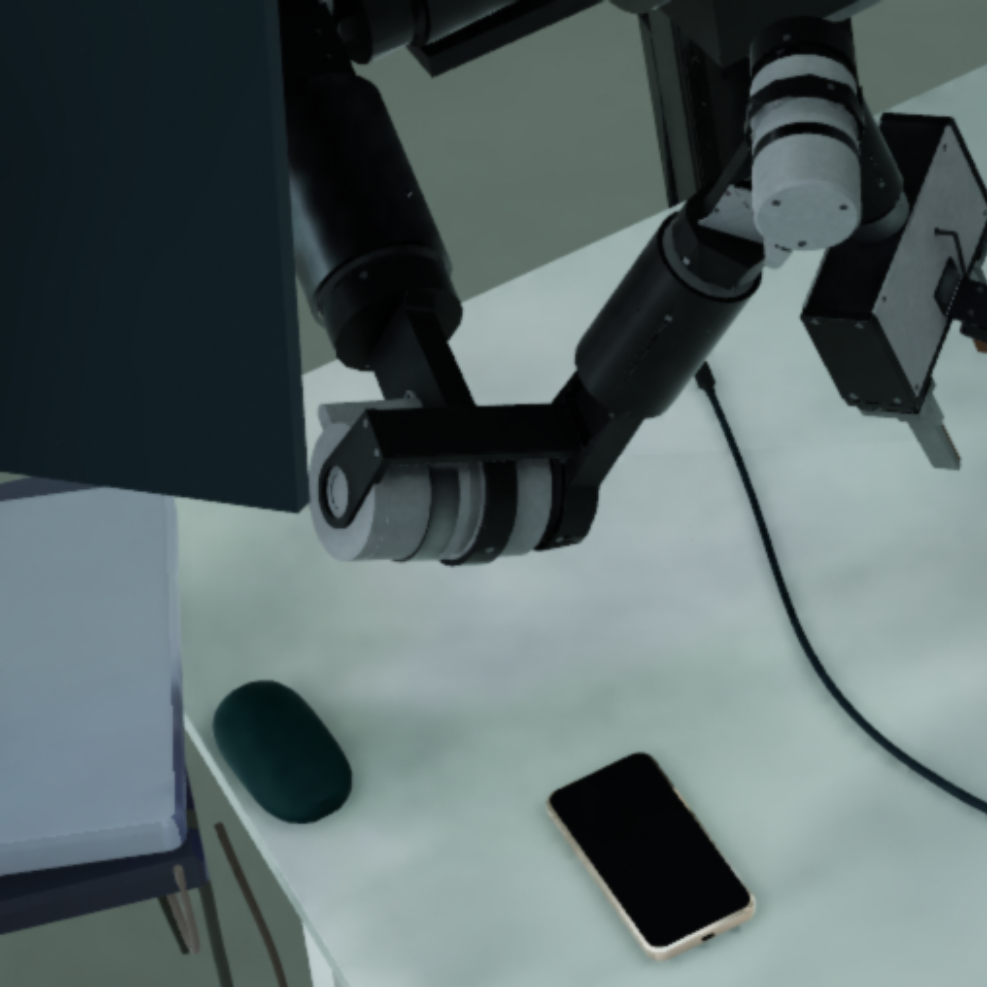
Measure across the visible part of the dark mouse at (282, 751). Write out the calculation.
Physical span ≈ 6.2 cm
Edges: (242, 782), (322, 722)
Span in pixels = √((322 − 242)² + (782 − 722)²) = 100 px
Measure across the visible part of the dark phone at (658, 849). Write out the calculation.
Physical span ≈ 7.4 cm
Edges: (602, 889), (699, 822)
Span in pixels = √((699 − 602)² + (889 − 822)²) = 118 px
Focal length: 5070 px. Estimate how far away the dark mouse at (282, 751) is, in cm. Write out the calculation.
Distance from the camera = focal length × physical span ÷ span in pixels = 5070 × 6.2 ÷ 100 = 314.3 cm
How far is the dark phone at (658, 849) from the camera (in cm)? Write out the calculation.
Distance from the camera = focal length × physical span ÷ span in pixels = 5070 × 7.4 ÷ 118 = 317.9 cm
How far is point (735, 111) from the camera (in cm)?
366.3
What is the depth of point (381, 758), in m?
3.163
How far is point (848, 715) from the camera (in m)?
3.145
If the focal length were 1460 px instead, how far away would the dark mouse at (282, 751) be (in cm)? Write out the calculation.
Distance from the camera = focal length × physical span ÷ span in pixels = 1460 × 6.2 ÷ 100 = 90.5 cm
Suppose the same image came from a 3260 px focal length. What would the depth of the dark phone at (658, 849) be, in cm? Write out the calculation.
Distance from the camera = focal length × physical span ÷ span in pixels = 3260 × 7.4 ÷ 118 = 204.4 cm
